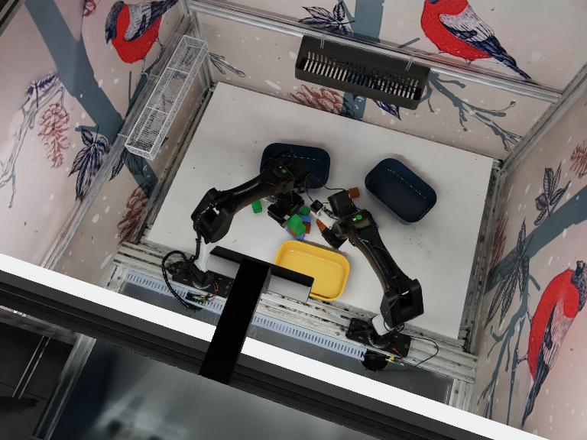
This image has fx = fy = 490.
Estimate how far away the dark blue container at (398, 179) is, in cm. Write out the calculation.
Actual size ~ 25.0 cm
Opposite edges: (373, 168), (426, 214)
Apparent size = sqrt((426 - 373)**2 + (214 - 168)**2) = 70 px
Depth = focal length * actual size / apparent size = 490 * 25.0 / 70 = 175.0 cm
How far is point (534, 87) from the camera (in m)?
1.473
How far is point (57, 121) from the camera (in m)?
1.189
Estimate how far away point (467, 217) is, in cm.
176.6
